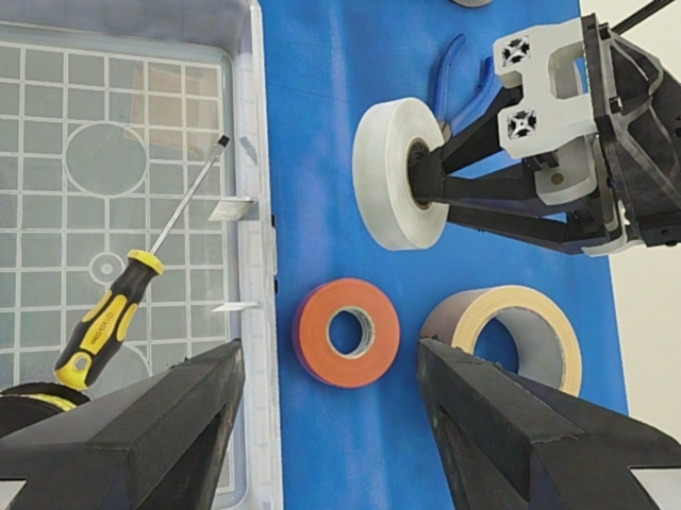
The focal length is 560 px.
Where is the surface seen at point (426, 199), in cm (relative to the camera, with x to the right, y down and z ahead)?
(4.2, -2.7, 27.4)

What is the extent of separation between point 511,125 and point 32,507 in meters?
0.180

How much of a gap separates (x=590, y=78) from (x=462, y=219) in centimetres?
12.2

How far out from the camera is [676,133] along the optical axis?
0.223 meters

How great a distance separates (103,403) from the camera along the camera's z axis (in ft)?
0.346

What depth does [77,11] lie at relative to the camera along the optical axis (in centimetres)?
33.9

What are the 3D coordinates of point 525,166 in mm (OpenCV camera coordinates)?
(74, -36, 226)

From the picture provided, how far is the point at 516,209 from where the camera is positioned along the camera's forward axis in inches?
9.44

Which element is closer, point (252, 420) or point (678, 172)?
point (678, 172)

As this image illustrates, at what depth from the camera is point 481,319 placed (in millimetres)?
386

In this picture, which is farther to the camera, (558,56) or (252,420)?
(252,420)

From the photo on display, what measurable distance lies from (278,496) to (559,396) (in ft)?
0.739

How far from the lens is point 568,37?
7.63 inches

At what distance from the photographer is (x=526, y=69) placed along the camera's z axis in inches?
7.87

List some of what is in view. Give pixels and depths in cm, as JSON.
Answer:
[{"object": "red tape roll", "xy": [341, 368], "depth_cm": 37.7}, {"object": "white tape roll", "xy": [387, 221], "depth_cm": 25.4}, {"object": "blue-handled needle-nose pliers", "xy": [468, 107], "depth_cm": 45.9}]

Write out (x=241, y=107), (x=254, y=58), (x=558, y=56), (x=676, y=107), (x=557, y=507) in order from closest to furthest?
(x=557, y=507), (x=558, y=56), (x=676, y=107), (x=254, y=58), (x=241, y=107)

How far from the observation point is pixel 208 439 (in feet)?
0.435

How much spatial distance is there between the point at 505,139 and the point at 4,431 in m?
0.242
